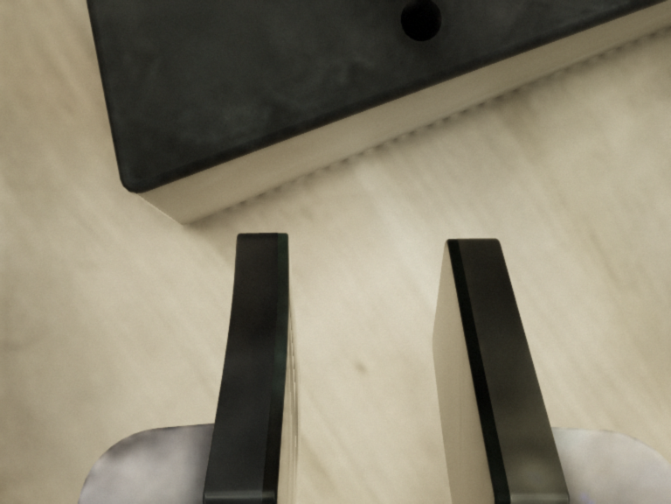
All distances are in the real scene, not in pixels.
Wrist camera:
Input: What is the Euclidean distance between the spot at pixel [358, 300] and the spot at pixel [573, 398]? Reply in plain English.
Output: Straight-line distance, the spot at pixel [358, 300] to the spot at pixel [573, 398]: 7 cm.
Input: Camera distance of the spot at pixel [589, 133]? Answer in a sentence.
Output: The estimated depth of the spot at pixel [589, 133] from the camera is 18 cm.
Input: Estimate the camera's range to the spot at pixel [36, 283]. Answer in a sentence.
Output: The depth of the spot at pixel [36, 283] is 19 cm.
